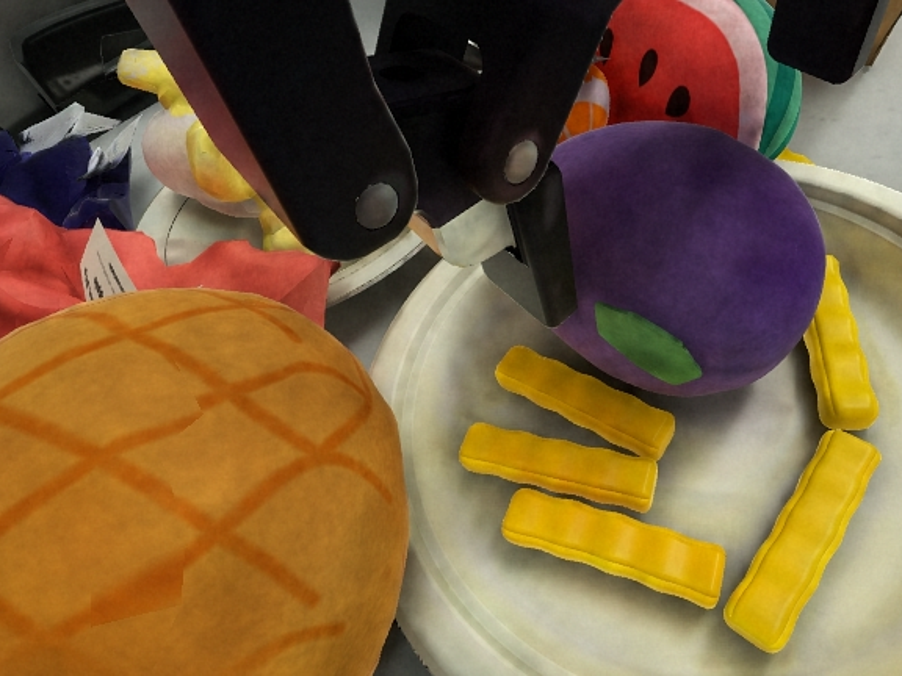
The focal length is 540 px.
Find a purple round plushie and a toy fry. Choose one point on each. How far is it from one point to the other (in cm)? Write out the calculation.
Purple round plushie: at (694, 257), depth: about 11.1 cm
Toy fry: at (536, 526), depth: about 13.1 cm
Difference in the image plane: about 7.0 cm
Depth difference = 13.1 - 11.1 = 2.0 cm
Total distance = sqrt(difference in the image plane^2 + depth difference^2) = sqrt(7.0^2 + 2.0^2) = 7.3 cm
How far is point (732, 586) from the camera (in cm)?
12.3
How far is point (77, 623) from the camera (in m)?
0.066
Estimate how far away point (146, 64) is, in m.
0.201
